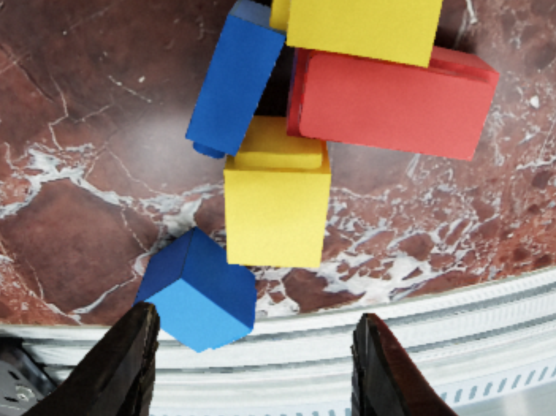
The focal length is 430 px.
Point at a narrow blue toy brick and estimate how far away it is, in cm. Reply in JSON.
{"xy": [254, 59], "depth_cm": 10.8}
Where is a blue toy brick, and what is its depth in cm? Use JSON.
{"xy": [194, 276], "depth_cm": 15.9}
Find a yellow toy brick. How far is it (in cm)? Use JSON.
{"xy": [396, 7], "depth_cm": 9.6}
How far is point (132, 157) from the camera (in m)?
0.164
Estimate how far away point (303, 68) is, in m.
0.121
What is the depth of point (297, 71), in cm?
12.1
